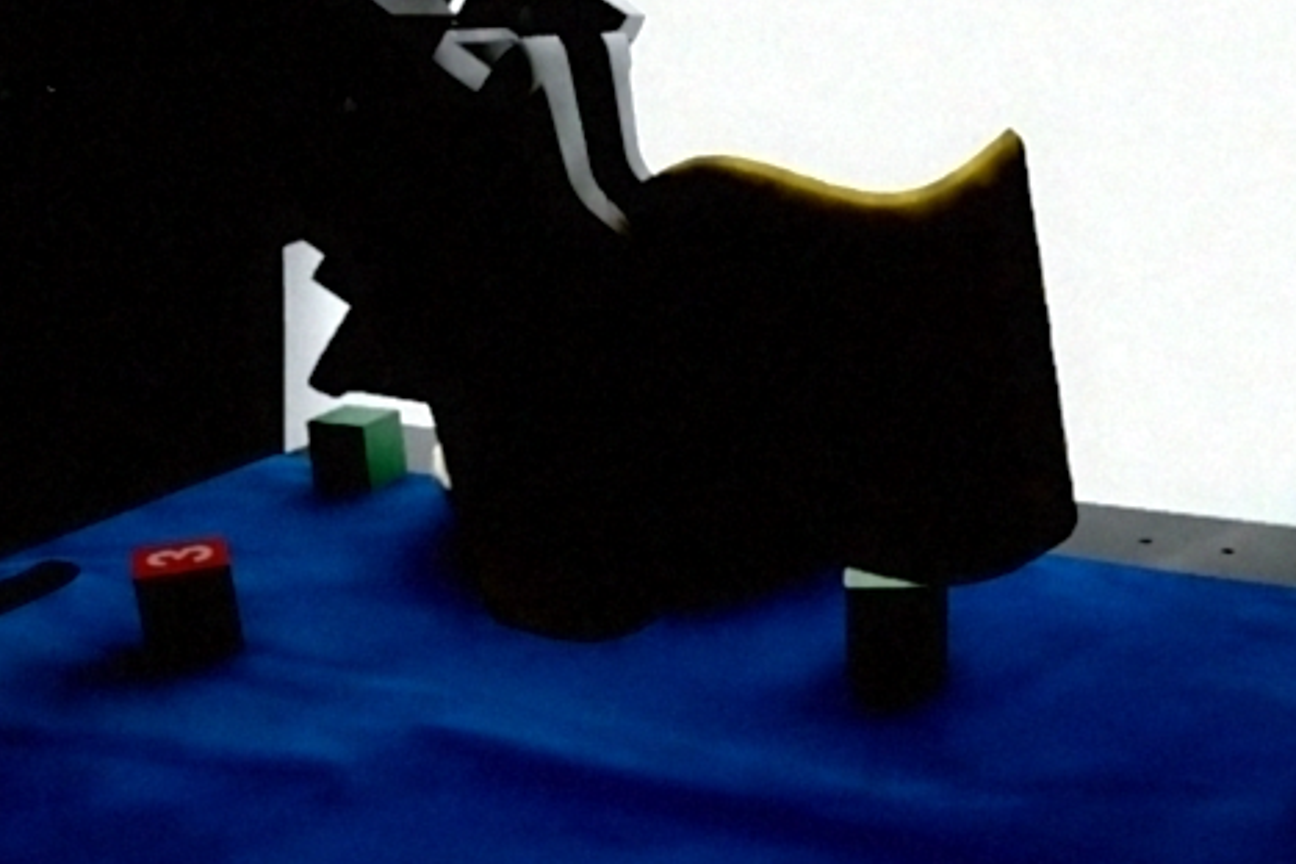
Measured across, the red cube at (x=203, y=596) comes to 3 cm.
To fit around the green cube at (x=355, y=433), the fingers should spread 4 cm.
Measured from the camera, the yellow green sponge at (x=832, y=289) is 24 cm away.
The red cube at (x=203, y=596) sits 49 cm from the camera.
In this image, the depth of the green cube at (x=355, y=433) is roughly 65 cm.
